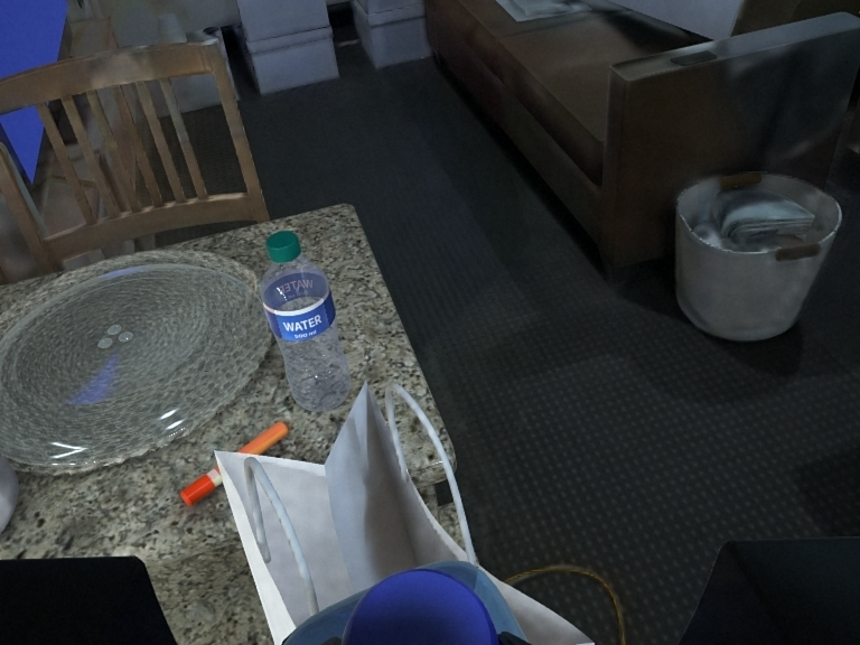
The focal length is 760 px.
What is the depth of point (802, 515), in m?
1.735
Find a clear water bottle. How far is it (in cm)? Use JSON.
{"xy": [312, 347], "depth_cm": 73.1}
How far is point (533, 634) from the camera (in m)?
0.419
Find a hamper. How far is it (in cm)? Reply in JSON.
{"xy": [792, 256], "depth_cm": 191.2}
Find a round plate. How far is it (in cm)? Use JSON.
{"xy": [139, 337], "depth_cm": 86.7}
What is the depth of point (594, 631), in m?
1.584
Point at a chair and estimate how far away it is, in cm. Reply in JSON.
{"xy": [202, 207], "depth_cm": 156.5}
